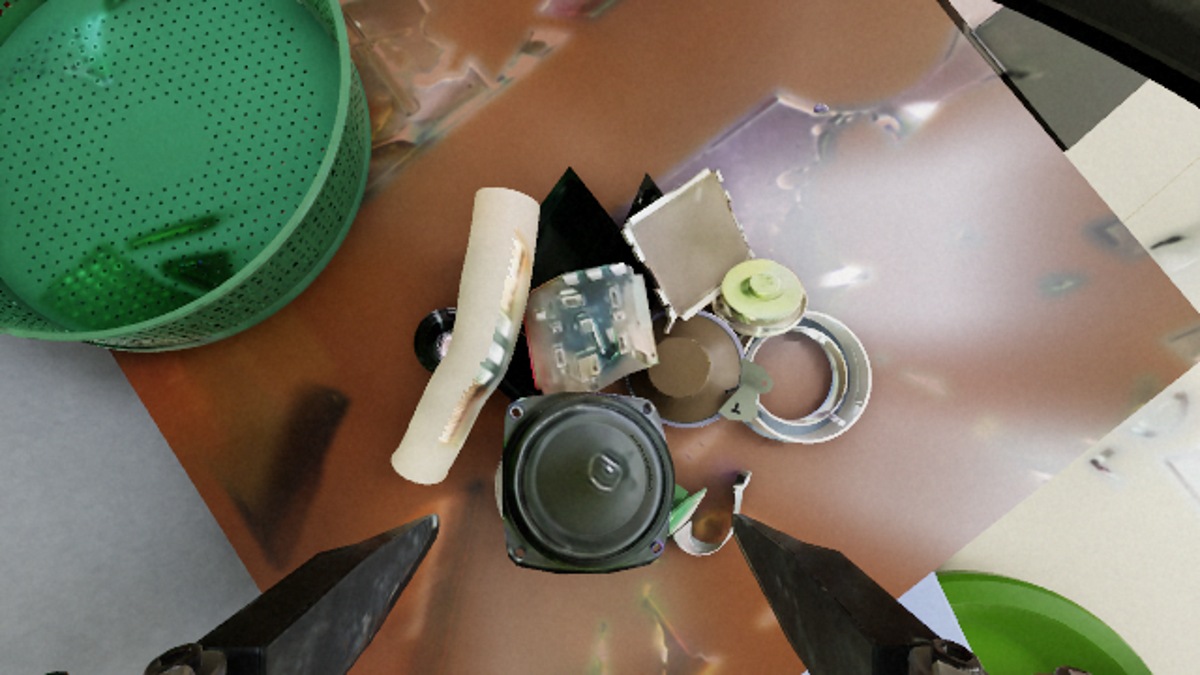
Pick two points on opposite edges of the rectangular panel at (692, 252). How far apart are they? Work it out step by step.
True size: about 6.7 cm
Edges: (667, 193), (712, 299)
Size in the image = sqrt((712 - 667)^2 + (299 - 193)^2) = 115 px
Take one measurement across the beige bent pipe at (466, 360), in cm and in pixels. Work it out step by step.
True size: about 14.6 cm
Edges: (427, 483), (520, 193)
Size in the image = sqrt((520 - 427)^2 + (483 - 193)^2) = 305 px
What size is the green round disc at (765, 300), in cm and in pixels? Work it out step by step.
True size: about 4.8 cm
Edges: (724, 278), (800, 319)
Size in the image = sqrt((800 - 724)^2 + (319 - 278)^2) = 86 px
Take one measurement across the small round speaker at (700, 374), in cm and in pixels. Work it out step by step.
True size: about 6.7 cm
Edges: (674, 427), (725, 324)
Size in the image = sqrt((725 - 674)^2 + (427 - 324)^2) = 115 px
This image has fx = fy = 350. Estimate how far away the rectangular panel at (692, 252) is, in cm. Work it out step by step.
Depth = focal length * true size / size in the image = 350 * 6.7 / 115 = 20.4 cm
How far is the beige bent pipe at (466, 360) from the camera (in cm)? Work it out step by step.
Depth = focal length * true size / size in the image = 350 * 14.6 / 305 = 16.8 cm
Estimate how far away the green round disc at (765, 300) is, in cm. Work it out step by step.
Depth = focal length * true size / size in the image = 350 * 4.8 / 86 = 19.5 cm
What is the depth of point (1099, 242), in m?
0.229
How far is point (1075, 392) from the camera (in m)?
0.223
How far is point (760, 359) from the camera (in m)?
0.224
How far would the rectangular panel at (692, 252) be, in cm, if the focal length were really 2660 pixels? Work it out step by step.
Depth = focal length * true size / size in the image = 2660 * 6.7 / 115 = 155.0 cm
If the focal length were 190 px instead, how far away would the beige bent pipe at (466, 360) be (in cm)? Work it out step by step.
Depth = focal length * true size / size in the image = 190 * 14.6 / 305 = 9.1 cm
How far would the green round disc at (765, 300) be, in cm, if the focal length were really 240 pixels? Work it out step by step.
Depth = focal length * true size / size in the image = 240 * 4.8 / 86 = 13.4 cm
